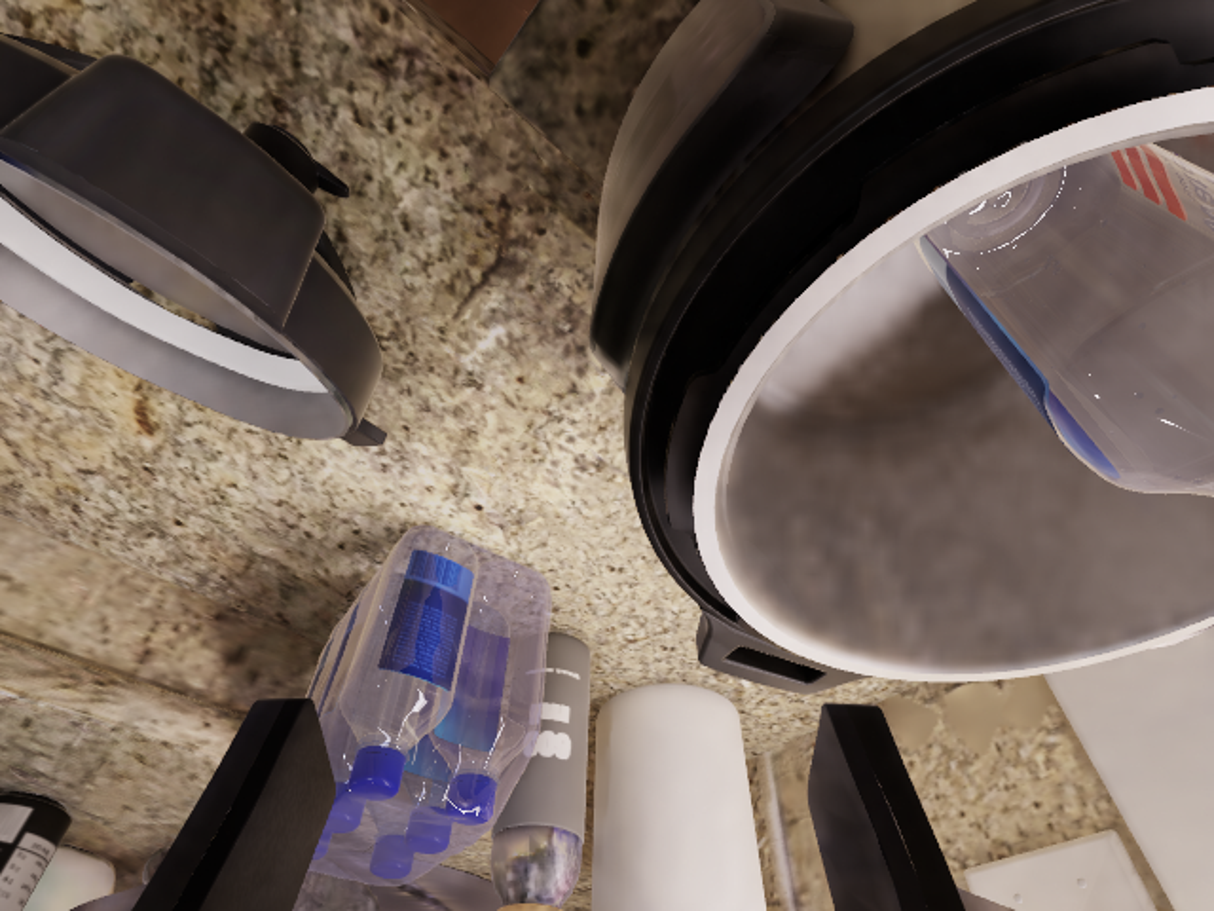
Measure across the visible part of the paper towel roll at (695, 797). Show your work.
Actual size: about 14.0 cm
Endpoints: (594, 797), (750, 797)
Apparent size = 750 - 594 = 156 px
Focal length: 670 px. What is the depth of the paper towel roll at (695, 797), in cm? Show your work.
Distance = focal length * actual size / apparent size = 670 * 14.0 / 156 = 60.1 cm
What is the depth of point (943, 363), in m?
0.313
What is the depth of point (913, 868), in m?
0.074
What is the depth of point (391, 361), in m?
0.408
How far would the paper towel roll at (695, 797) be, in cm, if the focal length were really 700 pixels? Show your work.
Distance = focal length * actual size / apparent size = 700 * 14.0 / 156 = 62.8 cm
